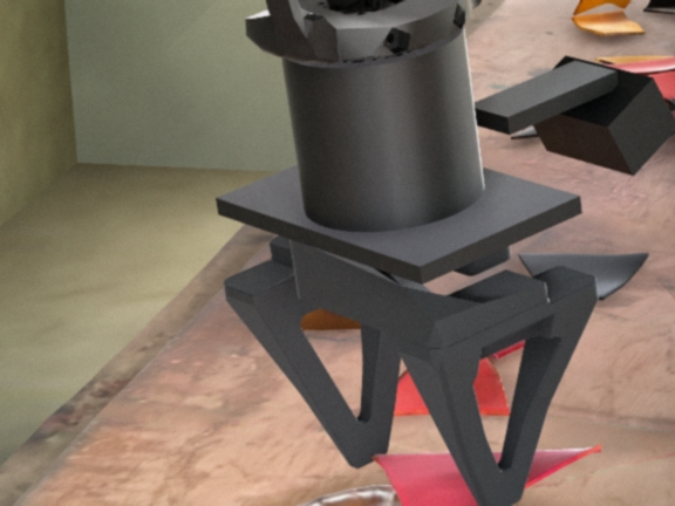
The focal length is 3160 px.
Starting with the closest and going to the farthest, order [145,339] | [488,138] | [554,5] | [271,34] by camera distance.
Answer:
[271,34] → [145,339] → [488,138] → [554,5]

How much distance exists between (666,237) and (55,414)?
298 mm

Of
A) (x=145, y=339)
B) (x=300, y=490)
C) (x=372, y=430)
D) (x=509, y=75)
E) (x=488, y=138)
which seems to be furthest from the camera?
(x=509, y=75)

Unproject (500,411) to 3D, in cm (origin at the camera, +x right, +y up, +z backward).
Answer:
(6.4, -6.2, -123.0)

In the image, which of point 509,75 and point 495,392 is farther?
point 509,75

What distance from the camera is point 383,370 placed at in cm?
104.6

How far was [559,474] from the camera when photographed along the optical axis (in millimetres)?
1172

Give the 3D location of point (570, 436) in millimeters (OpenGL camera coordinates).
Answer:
(89, -70, -1207)

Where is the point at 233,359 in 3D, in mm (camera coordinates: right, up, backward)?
(-43, -44, -1303)

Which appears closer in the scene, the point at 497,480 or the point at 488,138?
the point at 497,480

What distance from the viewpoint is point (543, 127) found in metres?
1.046

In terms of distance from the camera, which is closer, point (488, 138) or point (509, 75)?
point (488, 138)

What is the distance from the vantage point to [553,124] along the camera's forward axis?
3.410 feet

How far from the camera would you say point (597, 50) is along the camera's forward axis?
67.63 inches

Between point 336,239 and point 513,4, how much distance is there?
874mm

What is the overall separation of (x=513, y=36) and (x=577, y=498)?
63.8cm

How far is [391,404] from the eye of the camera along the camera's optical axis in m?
1.051

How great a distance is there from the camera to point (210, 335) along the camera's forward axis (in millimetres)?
1331

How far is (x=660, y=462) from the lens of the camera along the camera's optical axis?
46.40 inches

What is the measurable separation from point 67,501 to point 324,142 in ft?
0.869

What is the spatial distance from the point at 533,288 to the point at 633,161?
82 millimetres

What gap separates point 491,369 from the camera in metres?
1.257

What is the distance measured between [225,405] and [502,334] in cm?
31.5
